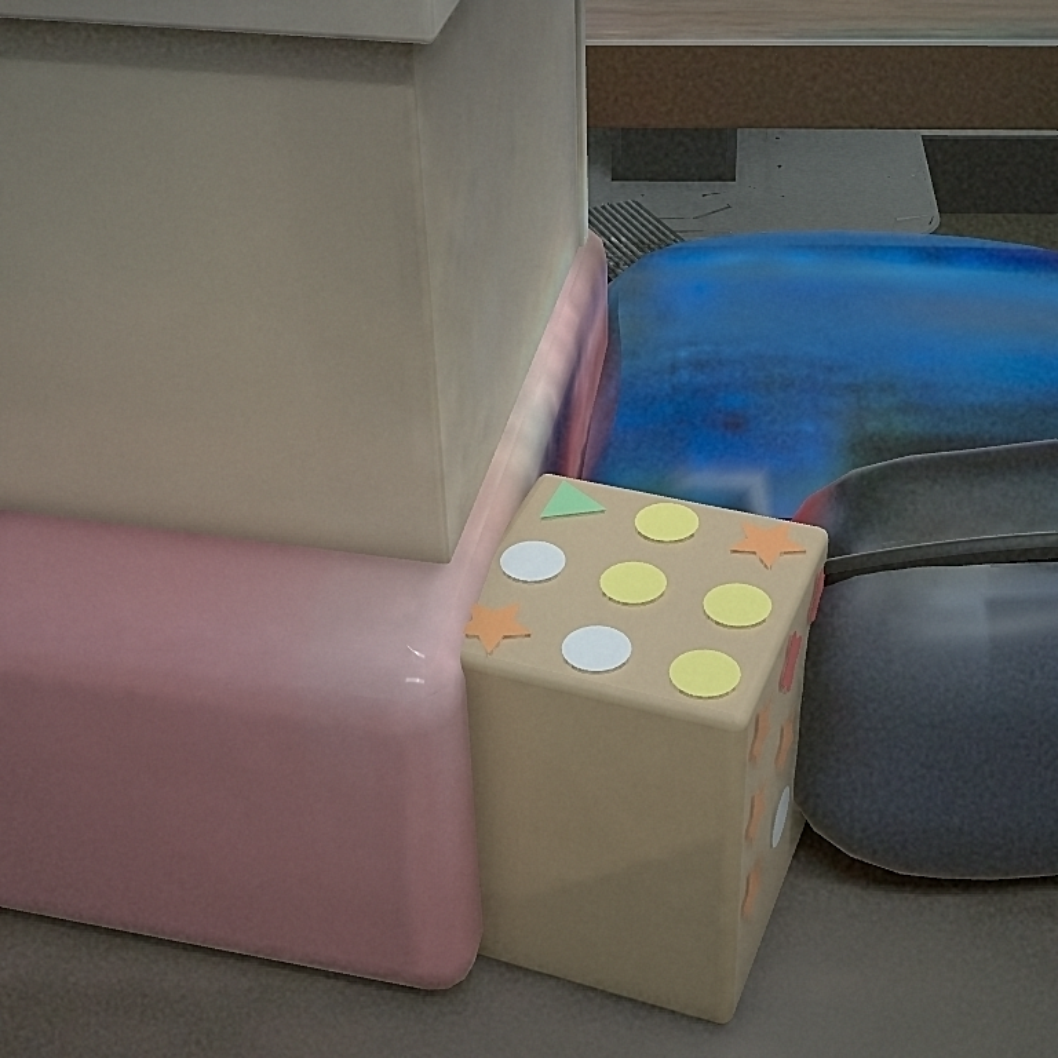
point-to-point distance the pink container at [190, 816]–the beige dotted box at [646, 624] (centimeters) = 9
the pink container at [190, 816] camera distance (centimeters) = 32
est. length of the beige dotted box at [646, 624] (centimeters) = 9
